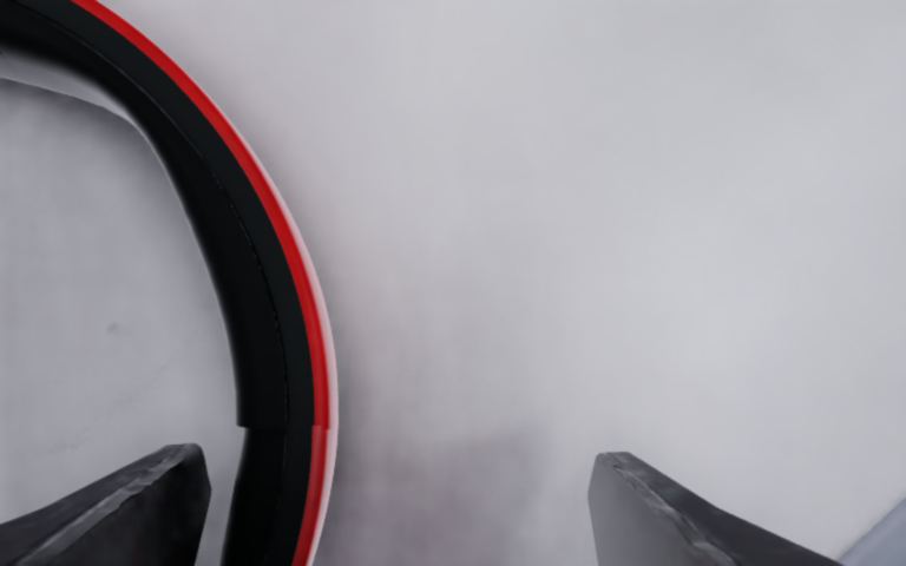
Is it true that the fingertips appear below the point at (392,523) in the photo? No.
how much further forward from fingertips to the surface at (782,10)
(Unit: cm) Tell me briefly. Still 7.2 cm.
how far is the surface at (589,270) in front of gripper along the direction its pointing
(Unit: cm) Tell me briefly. 4.2 cm forward.
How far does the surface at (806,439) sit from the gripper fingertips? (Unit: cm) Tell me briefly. Around 8.7 cm, I'd say.
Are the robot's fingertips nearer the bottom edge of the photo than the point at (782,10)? Yes.
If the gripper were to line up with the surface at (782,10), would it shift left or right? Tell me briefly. right
